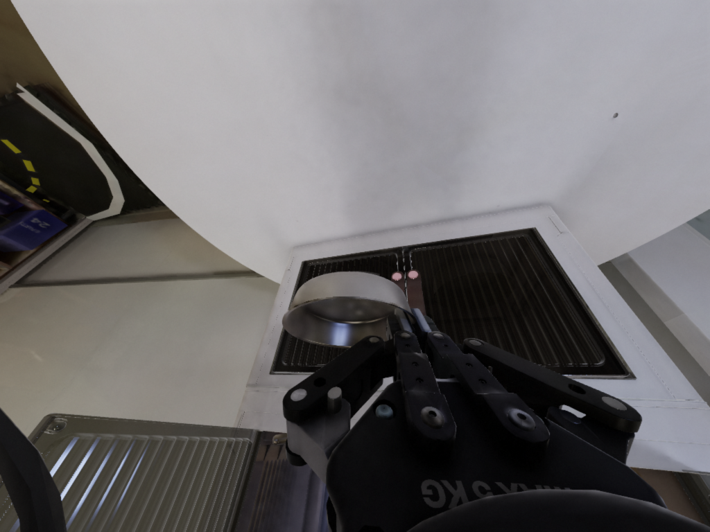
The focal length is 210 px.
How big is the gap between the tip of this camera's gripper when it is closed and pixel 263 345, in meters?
0.26

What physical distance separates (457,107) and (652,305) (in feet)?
2.02

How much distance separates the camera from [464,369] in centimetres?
8.6

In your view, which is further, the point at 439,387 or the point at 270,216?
the point at 270,216

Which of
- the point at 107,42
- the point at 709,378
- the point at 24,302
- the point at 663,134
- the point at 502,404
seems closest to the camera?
the point at 502,404

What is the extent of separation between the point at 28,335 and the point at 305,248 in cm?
130.7

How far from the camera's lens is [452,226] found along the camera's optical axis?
1.204 feet

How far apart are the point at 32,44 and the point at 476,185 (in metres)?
1.60

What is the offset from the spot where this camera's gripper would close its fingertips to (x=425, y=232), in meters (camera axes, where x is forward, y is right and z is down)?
(0.212, 0.085, -0.102)

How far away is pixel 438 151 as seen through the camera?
0.29 m

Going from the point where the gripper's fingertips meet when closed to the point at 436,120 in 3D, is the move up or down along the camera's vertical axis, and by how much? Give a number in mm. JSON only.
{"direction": "up", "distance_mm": 222}

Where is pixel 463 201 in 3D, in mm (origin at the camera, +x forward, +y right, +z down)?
(349, 176, -105)

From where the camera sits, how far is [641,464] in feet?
0.54

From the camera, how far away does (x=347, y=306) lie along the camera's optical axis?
0.18 meters

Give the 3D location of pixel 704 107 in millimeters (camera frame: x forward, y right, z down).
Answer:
(237, 385, -175)

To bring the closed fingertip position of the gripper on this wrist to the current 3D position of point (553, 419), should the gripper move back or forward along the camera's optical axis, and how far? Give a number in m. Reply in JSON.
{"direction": "back", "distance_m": 0.087}

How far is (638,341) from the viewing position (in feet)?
0.69

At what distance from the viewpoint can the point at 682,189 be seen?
1.014ft

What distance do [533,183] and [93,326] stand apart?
1.42 m

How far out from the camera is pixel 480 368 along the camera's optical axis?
87 mm

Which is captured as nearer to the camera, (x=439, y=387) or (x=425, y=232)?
(x=439, y=387)

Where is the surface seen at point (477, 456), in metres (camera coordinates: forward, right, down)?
(0.060, 0.034, 0.053)

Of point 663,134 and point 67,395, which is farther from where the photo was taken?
point 67,395

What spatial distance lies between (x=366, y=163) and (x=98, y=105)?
14.04 inches

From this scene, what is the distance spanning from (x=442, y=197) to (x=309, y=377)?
1.122 feet

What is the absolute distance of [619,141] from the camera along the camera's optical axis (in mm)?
268

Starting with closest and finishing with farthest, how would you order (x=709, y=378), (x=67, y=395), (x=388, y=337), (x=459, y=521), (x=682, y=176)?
1. (x=459, y=521)
2. (x=388, y=337)
3. (x=682, y=176)
4. (x=709, y=378)
5. (x=67, y=395)
